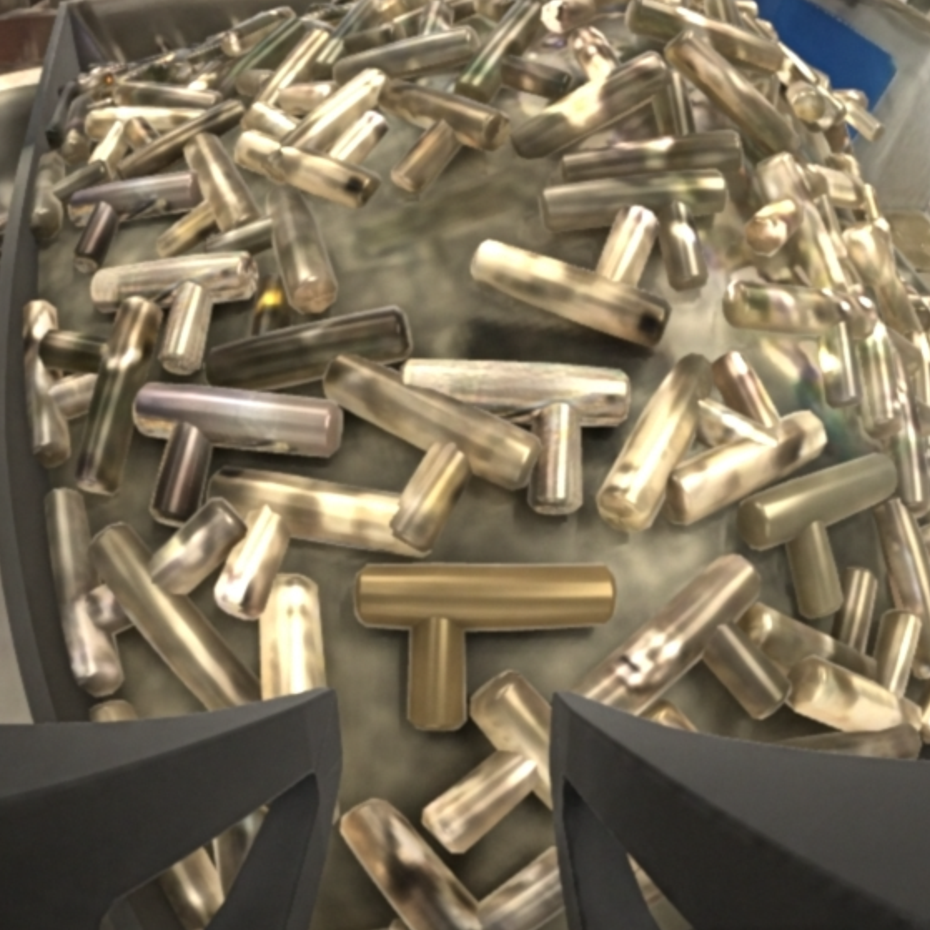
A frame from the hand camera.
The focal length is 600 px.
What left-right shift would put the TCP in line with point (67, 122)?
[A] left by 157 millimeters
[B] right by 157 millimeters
[A]
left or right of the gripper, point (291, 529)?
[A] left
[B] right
[A]
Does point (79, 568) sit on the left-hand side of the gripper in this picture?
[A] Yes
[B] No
[A]
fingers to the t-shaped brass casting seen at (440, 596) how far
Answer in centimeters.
2.7 centimeters
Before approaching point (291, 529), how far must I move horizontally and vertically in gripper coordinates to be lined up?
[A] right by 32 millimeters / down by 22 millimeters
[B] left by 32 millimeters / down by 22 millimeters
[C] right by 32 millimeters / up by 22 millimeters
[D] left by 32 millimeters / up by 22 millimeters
[D]
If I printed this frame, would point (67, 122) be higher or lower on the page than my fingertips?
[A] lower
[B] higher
[B]
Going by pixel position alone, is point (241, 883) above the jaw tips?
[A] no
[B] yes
[A]
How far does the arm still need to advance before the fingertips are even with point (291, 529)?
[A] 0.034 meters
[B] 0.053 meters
[A]
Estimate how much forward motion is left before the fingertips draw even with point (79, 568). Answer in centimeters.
2.4 centimeters
